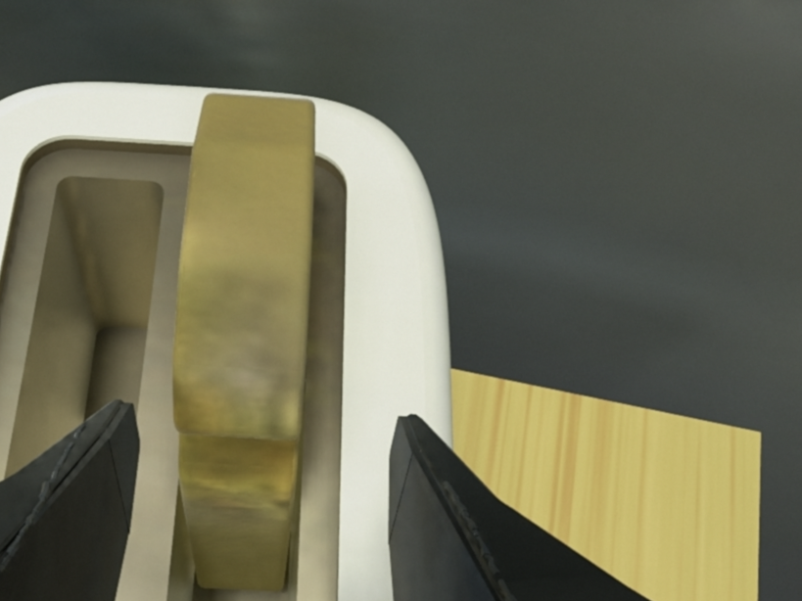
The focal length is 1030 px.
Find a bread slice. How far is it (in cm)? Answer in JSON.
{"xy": [229, 359], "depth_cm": 19.1}
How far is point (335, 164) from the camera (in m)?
0.270
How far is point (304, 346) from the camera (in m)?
0.192
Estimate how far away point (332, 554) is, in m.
0.228
